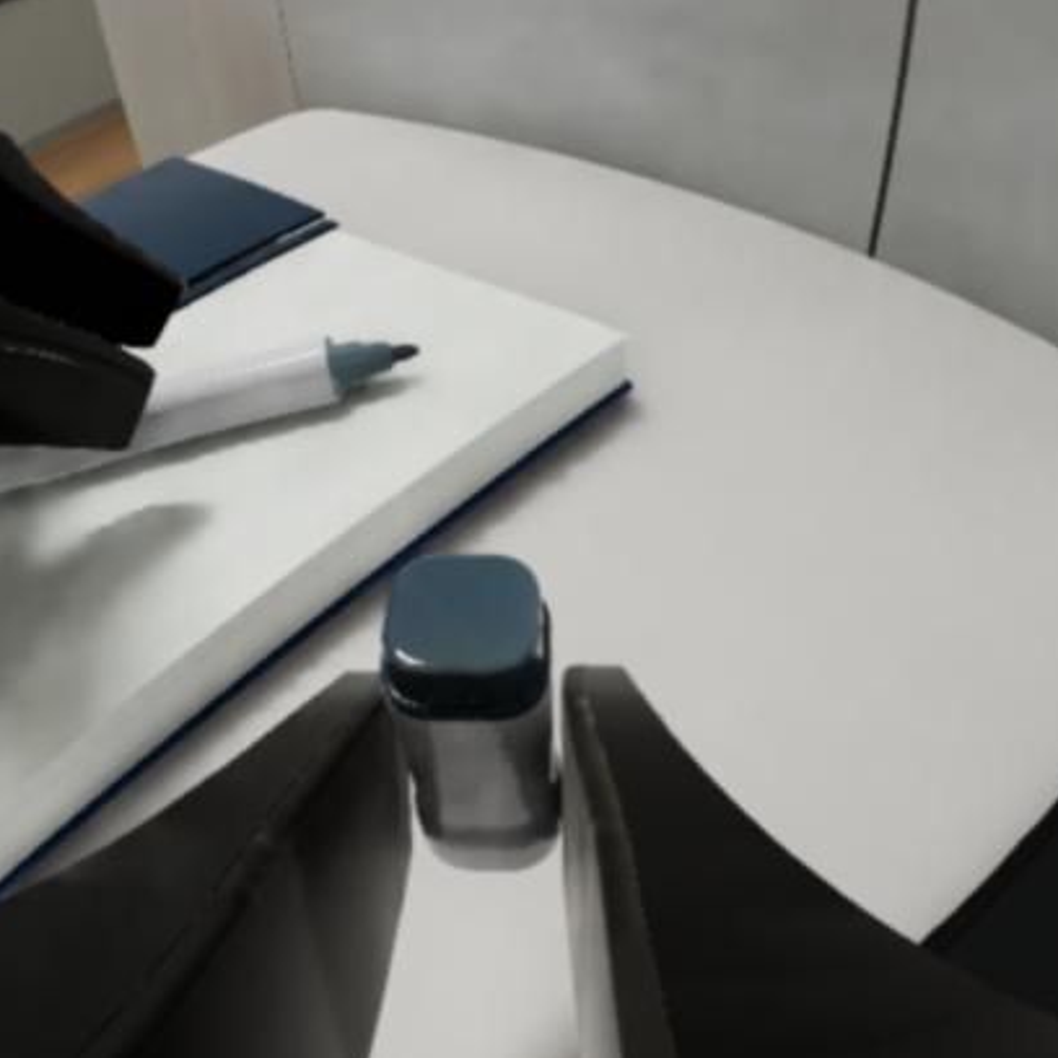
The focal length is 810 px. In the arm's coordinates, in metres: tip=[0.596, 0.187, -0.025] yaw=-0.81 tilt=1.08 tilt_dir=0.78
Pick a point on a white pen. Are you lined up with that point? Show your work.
White pen: at (237, 387)
Where the gripper would land if lowered straight down: (528, 914)
Error right in the picture ~ -0.070 m
Error up in the picture ~ 0.112 m
Picture right, in the arm's axes = (cos(yaw), sin(yaw)) = (cos(-0.81), sin(-0.81)) = (0.689, -0.724)
Picture up, in the arm's axes = (-sin(yaw), cos(yaw)) = (0.724, 0.689)
Move = error right * picture right + error up * picture up = -0.070 * (0.689, -0.724) + 0.112 * (0.724, 0.689) = (0.033, 0.128) m
Target = tip + move = (0.596, 0.187) + (0.033, 0.128) = (0.629, 0.315) m
Distance to move = sqrt(0.033**2 + 0.128**2) = 0.132 m
Lined up (within 0.02 m)? 0.132 >= 0.02, so no
